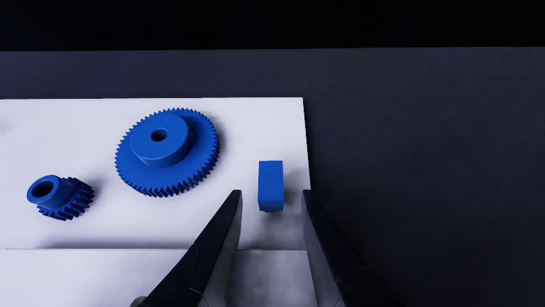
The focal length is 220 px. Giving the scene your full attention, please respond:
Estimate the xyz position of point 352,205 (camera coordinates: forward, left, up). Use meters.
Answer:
(0.135, -0.048, -0.031)

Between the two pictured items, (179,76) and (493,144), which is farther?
(179,76)

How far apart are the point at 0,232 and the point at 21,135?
72 millimetres

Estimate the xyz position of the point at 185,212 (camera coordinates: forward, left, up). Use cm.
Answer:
(12.7, 5.0, -3.3)

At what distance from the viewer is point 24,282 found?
9.8 centimetres

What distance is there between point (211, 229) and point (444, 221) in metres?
0.131

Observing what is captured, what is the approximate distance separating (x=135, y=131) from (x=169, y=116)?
0.021 metres

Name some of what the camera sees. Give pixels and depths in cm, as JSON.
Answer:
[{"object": "blue large gear", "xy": [167, 163], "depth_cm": 12.8}]

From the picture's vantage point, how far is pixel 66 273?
0.326 feet

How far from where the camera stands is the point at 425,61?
0.667 feet

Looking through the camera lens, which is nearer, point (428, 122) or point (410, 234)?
point (410, 234)

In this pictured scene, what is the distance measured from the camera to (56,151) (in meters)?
0.150

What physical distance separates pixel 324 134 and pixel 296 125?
2.2 cm

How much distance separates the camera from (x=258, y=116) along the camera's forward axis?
0.163 m

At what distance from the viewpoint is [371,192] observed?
13.9 cm

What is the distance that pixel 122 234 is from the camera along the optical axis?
0.397 ft

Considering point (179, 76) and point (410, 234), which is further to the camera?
point (179, 76)

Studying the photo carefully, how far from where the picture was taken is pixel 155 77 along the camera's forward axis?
0.647ft
